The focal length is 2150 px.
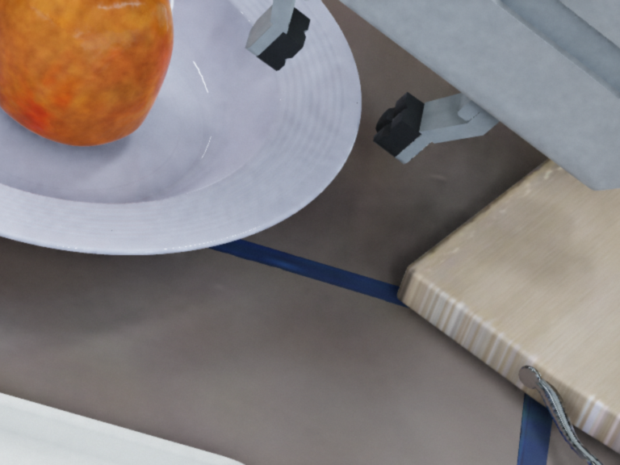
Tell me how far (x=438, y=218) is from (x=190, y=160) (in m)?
0.100

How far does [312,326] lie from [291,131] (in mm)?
76

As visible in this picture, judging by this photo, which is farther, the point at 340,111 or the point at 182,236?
the point at 340,111

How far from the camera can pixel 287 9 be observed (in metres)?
0.767

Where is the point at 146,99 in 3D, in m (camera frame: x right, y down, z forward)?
(-0.060, -0.049, 0.795)

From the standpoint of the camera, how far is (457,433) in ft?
2.490

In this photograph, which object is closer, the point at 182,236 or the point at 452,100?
the point at 182,236

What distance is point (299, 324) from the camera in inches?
30.67

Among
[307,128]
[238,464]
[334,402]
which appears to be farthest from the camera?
[307,128]

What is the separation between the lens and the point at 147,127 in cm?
82.7

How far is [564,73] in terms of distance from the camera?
0.757m

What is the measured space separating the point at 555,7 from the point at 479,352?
130 millimetres

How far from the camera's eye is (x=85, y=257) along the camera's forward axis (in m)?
0.776

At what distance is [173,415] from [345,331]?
8.2 cm

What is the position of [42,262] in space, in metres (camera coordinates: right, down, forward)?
(-0.096, 0.011, 0.769)

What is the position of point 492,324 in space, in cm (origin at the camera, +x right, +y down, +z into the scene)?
(6.6, 3.3, 77.9)

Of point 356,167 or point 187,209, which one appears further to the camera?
point 356,167

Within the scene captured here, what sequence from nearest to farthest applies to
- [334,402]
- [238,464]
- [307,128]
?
1. [238,464]
2. [334,402]
3. [307,128]

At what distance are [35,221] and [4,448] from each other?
0.081m

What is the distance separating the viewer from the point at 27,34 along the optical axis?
765 mm

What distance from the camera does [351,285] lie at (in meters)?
0.800

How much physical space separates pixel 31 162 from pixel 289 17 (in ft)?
0.366

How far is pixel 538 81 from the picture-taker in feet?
2.496
